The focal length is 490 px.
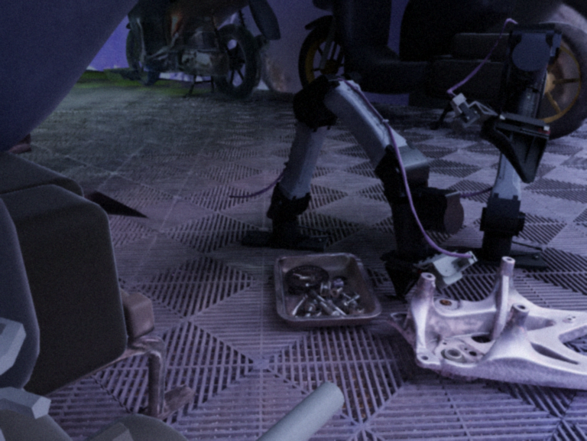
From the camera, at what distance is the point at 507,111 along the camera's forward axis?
2.739 feet

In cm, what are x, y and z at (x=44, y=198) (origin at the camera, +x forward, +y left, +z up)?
(46.2, 23.5, 2.1)

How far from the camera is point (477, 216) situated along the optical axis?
1.40m

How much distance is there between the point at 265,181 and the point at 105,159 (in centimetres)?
74.8

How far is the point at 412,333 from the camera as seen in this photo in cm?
76.7

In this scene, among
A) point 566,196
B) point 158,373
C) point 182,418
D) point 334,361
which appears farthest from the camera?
point 566,196

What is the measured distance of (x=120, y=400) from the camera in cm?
71.9

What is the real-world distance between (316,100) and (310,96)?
1.9cm

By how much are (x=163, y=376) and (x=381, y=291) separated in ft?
1.69

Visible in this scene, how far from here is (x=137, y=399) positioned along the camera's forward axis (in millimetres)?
721

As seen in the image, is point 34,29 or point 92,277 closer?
point 34,29

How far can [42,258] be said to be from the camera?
416 mm

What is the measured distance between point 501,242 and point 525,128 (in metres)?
0.33

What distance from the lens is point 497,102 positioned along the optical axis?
899 millimetres

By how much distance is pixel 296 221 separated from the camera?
3.937 ft

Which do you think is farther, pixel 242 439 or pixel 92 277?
pixel 242 439

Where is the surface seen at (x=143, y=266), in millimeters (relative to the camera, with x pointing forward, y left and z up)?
(1125, 346, -107)
